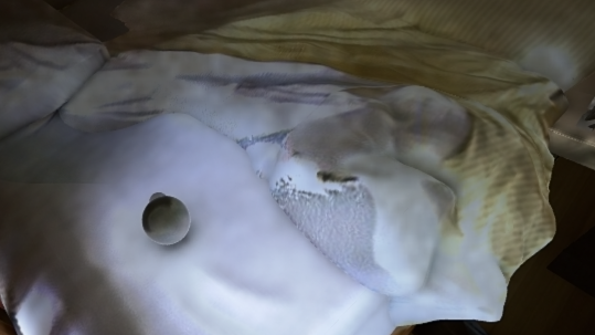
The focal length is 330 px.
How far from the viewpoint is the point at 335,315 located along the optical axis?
0.331 metres

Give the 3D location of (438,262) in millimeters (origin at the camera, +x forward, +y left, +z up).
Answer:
(364, -134, -105)

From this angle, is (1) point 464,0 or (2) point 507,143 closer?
(2) point 507,143

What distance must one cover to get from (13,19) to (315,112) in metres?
0.716

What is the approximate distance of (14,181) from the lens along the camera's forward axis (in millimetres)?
504

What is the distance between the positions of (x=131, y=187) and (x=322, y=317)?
34.2 centimetres

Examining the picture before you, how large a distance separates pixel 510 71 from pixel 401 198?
11.30 inches

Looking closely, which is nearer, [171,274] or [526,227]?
[171,274]

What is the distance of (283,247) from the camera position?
374 mm

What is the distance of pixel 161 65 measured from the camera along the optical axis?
0.670 m

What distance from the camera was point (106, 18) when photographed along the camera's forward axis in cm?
107.6

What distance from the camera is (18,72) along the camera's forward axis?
2.033 feet

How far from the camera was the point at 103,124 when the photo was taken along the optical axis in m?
0.616

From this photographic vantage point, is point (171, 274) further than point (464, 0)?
No

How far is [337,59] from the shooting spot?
593 millimetres

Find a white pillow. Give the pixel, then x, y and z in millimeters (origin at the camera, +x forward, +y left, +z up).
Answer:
[2, 75], at (603, 618, 188)

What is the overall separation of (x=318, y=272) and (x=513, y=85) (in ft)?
1.071

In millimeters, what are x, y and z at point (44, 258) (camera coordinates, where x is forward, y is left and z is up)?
(378, 360, -127)
